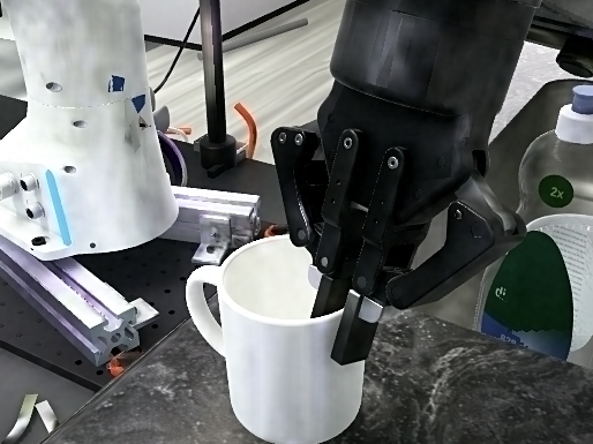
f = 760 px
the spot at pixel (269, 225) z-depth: 0.861m
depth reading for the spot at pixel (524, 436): 0.444m
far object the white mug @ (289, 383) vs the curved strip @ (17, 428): the curved strip
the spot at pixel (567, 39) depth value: 0.360m
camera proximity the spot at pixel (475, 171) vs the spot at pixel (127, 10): the spot at pixel (475, 171)
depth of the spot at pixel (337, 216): 0.345m
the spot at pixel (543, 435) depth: 0.445m
